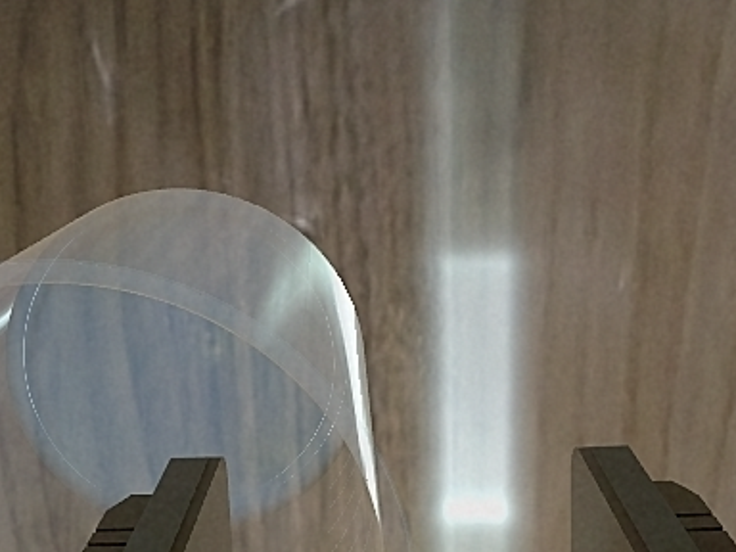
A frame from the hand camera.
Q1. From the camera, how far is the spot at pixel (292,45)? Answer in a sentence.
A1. In this image, the depth of the spot at pixel (292,45) is roughly 20.8 centimeters.

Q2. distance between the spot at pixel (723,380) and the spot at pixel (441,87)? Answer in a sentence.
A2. The 3D distance between the spot at pixel (723,380) and the spot at pixel (441,87) comes to 7.8 centimeters.

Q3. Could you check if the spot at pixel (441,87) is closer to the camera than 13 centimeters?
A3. No.

